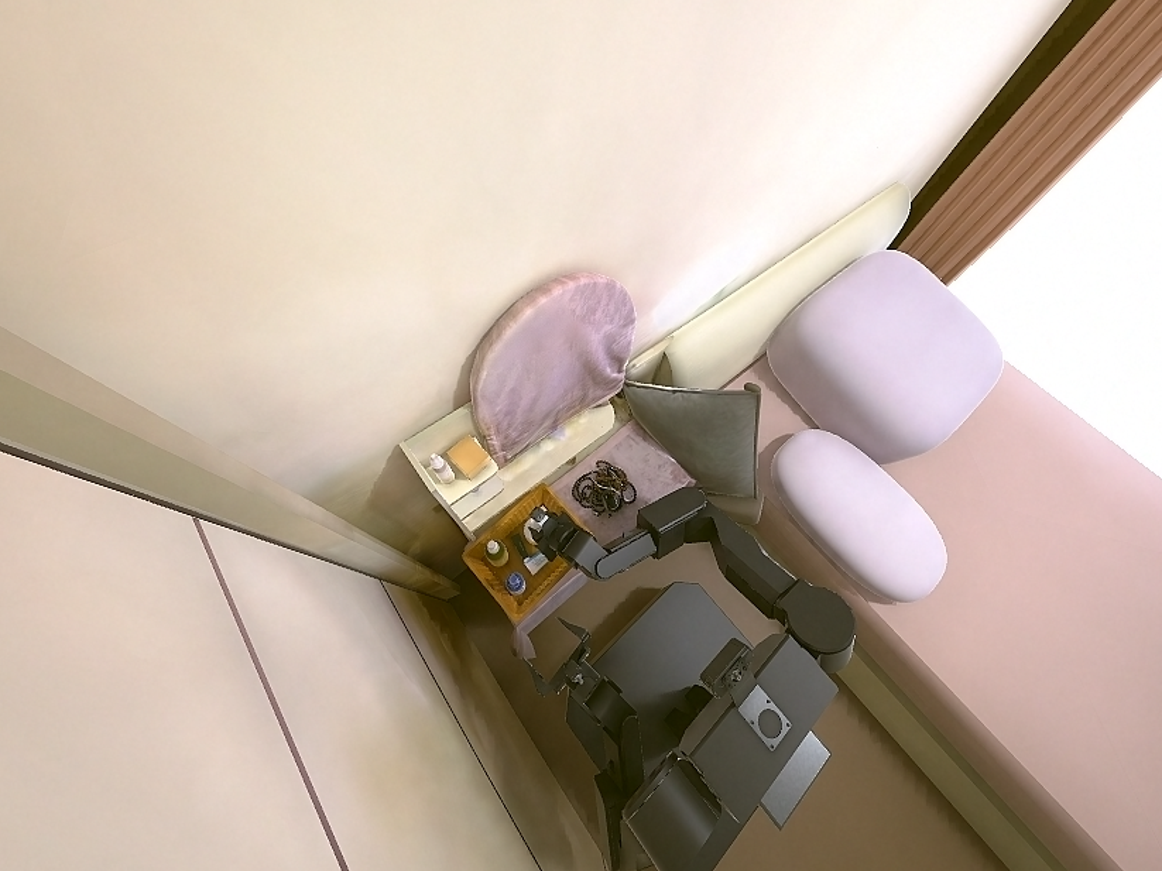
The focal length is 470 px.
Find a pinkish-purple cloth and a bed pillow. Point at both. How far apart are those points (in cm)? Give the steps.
Pinkish-purple cloth: pixel (562, 333), depth ~ 89.5 cm
Bed pillow: pixel (881, 561), depth ~ 140.7 cm
Offset in the image plane ~ 109.5 cm
Depth offset = 140.7 - 89.5 = 51.2 cm
Distance = sqrt(offset in the image plane**2 + depth offset**2) = sqrt(109.5**2 + 51.2**2) = 120.9 cm
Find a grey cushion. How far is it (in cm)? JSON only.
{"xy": [686, 419], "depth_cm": 128.9}
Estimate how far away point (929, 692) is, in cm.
142.5
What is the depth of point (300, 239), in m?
0.468
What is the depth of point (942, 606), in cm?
150.9
